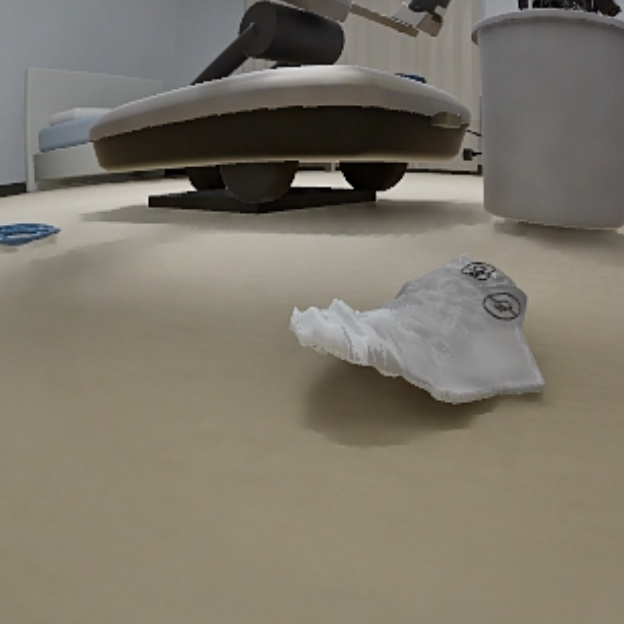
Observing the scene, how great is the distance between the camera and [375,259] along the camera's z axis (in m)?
0.36

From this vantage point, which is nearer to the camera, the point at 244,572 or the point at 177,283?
the point at 244,572

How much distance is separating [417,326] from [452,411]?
38 millimetres

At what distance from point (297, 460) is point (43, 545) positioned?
67 millimetres

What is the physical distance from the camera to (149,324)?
22.6cm

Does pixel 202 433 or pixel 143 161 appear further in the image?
pixel 143 161

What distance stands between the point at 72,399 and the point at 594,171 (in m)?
0.50

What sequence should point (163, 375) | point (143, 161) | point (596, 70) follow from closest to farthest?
1. point (163, 375)
2. point (596, 70)
3. point (143, 161)

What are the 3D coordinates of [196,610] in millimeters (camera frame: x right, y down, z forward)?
(-22, 53, 74)

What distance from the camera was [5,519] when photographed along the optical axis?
0.302 ft

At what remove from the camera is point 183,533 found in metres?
0.09

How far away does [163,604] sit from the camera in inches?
2.93

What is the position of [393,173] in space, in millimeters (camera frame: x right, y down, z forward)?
(141, -246, 818)

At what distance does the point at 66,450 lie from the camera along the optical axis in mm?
122

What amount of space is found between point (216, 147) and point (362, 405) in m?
0.54

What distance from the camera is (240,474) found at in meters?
0.11

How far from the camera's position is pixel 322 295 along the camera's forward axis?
10.51 inches
